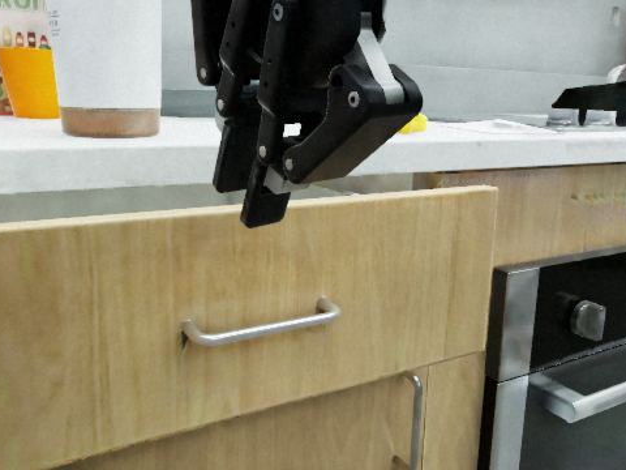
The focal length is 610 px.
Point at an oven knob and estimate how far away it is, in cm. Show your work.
Position in the image: (586, 321)
Edge pixels: (583, 336), (594, 303)
Apparent span = √((594 - 583)² + (336 - 303)²) = 35 px
Real span ≈ 4.2 cm
Depth = focal length × real span / apparent span = 610 × 4.2 / 35 = 73.2 cm
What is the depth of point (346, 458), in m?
0.598
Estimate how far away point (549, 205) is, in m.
0.680
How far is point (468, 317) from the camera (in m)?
0.535
